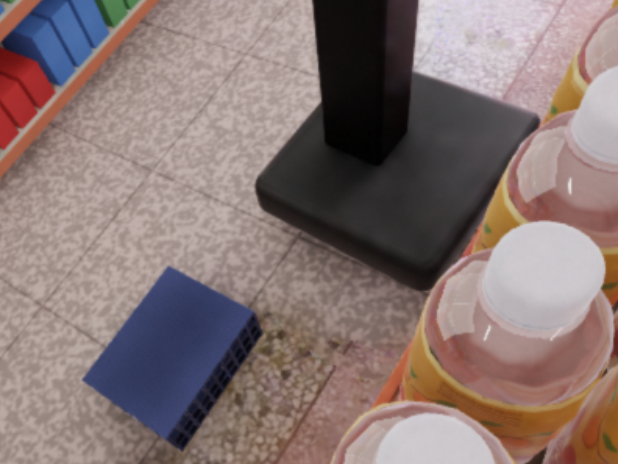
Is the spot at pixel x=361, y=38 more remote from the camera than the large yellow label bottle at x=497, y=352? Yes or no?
Yes
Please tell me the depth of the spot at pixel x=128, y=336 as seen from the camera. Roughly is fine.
5 feet or so.
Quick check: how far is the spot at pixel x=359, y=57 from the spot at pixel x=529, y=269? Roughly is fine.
Somewhere around 4 feet.
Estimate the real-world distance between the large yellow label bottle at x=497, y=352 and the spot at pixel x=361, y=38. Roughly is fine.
roughly 4 feet
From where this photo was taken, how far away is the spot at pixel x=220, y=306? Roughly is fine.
I'd say 5 feet.
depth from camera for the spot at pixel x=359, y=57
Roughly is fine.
Its depth is about 4 feet.
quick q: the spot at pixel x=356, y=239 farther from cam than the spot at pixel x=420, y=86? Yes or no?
No
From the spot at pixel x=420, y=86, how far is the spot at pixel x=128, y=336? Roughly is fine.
About 4 feet, straight-line.
